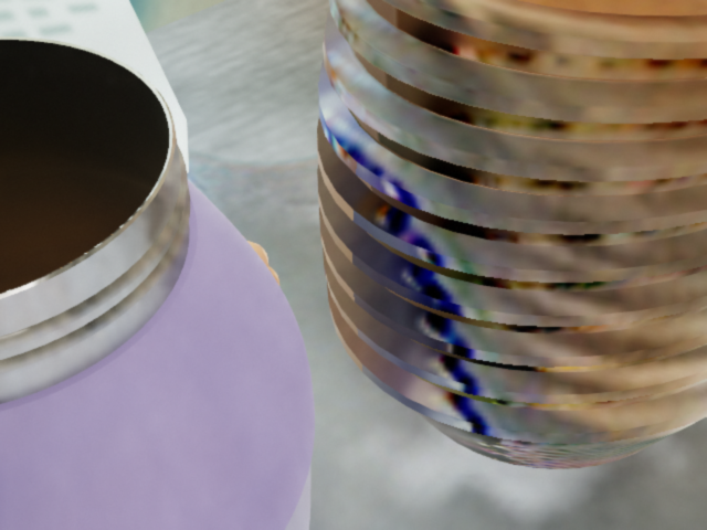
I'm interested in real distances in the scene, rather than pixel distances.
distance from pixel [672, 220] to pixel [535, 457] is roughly 8.7 cm
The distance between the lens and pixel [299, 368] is 17.6 cm.
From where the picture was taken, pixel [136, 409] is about 13.9 cm away.
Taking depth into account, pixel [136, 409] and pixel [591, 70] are 9.2 cm apart.
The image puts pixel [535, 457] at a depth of 23.8 cm.
